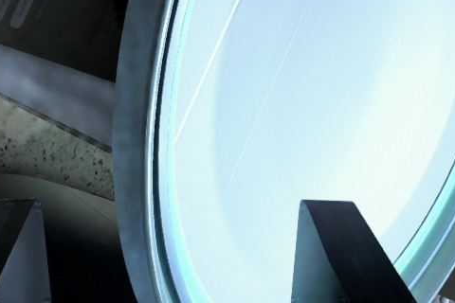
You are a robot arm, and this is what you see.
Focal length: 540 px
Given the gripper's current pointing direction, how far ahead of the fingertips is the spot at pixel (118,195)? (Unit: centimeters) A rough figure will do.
3

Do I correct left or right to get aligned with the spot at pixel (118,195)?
left

